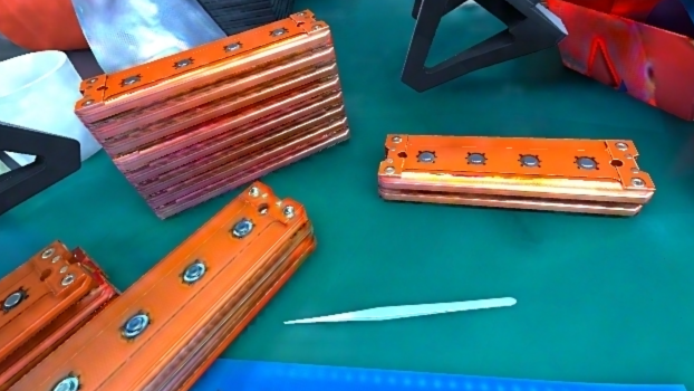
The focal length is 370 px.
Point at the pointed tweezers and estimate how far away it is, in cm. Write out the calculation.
Pixel: (384, 313)
Edge pixels: (299, 322), (514, 298)
Span in the image = √((514 - 299)² + (322 - 298)²) = 216 px
Actual span ≈ 14.1 cm
Depth = focal length × actual span / span in the image = 370 × 14.1 / 216 = 24.2 cm
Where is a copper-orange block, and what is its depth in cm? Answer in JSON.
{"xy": [47, 297], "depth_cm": 23.7}
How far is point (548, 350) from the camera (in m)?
0.216
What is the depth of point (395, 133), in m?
0.384
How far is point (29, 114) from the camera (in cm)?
37.0
